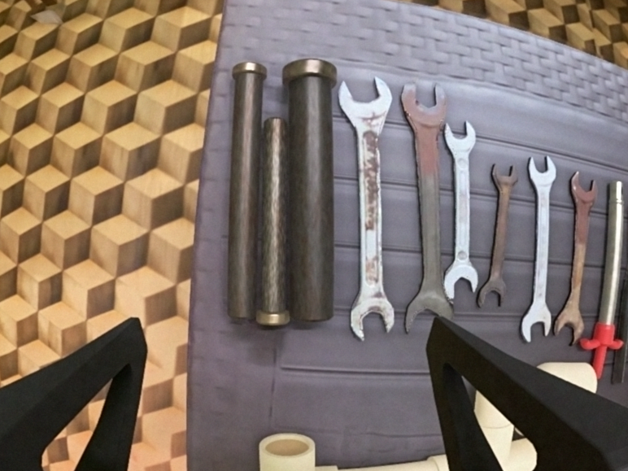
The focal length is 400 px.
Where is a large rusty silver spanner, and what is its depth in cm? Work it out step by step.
Pixel: (368, 123)
Edges: (365, 102), (377, 312)
Size in the image = sqrt((377 - 365)^2 + (312 - 102)^2) = 210 px
Actual size: about 15.2 cm
Distance from the camera = focal length * actual size / size in the image = 400 * 15.2 / 210 = 29.0 cm
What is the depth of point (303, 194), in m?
0.251
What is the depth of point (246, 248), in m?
0.260
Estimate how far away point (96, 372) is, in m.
0.084
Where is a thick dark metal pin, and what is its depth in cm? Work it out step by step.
Pixel: (311, 98)
Edges: (309, 58), (309, 322)
Size in the image = 322 - 58 = 264 px
Actual size: about 17.1 cm
Distance from the camera = focal length * actual size / size in the image = 400 * 17.1 / 264 = 25.9 cm
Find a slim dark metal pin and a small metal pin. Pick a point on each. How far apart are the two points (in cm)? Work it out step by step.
Slim dark metal pin: pixel (237, 277), depth: about 26.0 cm
Small metal pin: pixel (272, 167), depth: about 26.4 cm
Gap across the image: about 7.7 cm
Depth gap = 26.4 - 26.0 = 0.4 cm
Distance = sqrt(gap across the image^2 + depth gap^2) = sqrt(7.7^2 + 0.4^2) = 7.7 cm
